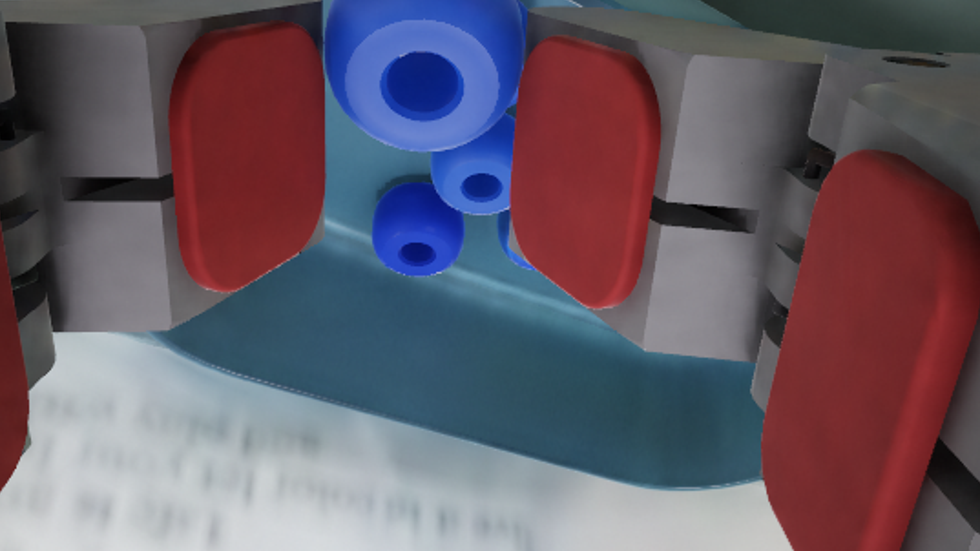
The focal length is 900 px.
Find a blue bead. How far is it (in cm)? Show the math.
Pixel: (431, 44)
Edge pixels: (323, 41), (523, 41)
Size in the image = 523 - 323 = 200 px
Actual size ≈ 2.7 cm
Distance = focal length × actual size / size in the image = 900 × 2.7 / 200 = 12.2 cm
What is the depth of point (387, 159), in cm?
26.5
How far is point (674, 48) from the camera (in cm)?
9.6
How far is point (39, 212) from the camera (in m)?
0.094
